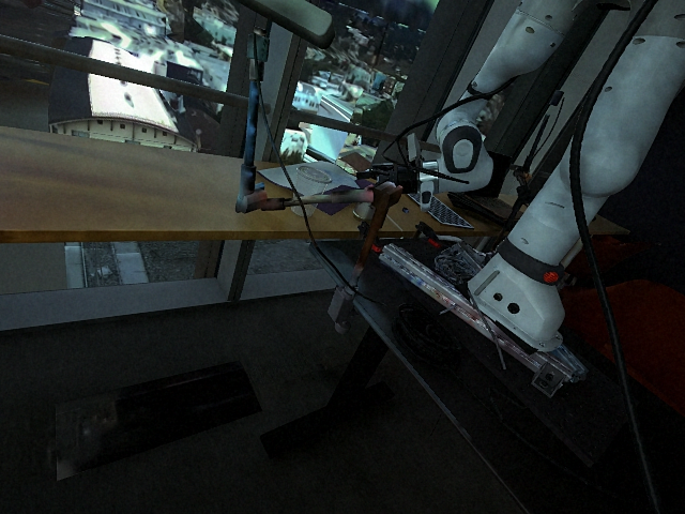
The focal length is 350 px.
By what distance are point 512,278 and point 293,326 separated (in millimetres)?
1140

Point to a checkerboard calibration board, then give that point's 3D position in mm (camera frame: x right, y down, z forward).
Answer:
(438, 215), at (376, -161, 1370)

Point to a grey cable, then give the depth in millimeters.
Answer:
(466, 276), 902 millimeters

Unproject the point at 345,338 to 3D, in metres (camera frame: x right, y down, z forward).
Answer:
(0.012, 0.406, 1.708)

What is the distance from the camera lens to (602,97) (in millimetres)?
591

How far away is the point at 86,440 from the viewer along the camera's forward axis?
3.168 ft

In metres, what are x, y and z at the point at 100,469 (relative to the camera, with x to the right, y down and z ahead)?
(-0.663, 0.581, 0.925)

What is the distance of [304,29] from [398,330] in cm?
51.1

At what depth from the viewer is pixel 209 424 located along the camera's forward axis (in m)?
1.128

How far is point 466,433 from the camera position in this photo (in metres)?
0.532

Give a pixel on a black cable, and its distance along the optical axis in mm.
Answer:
[435, 353], 600 mm

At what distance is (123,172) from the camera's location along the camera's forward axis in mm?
809

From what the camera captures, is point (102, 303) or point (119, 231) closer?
point (119, 231)

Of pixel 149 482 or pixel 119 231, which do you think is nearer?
pixel 119 231

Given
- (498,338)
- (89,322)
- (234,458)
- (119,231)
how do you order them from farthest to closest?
(89,322)
(234,458)
(498,338)
(119,231)

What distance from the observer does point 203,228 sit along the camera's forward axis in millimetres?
735

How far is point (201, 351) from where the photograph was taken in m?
1.350

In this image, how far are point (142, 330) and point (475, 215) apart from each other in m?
1.500

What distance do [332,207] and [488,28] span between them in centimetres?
127.1

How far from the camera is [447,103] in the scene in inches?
70.97
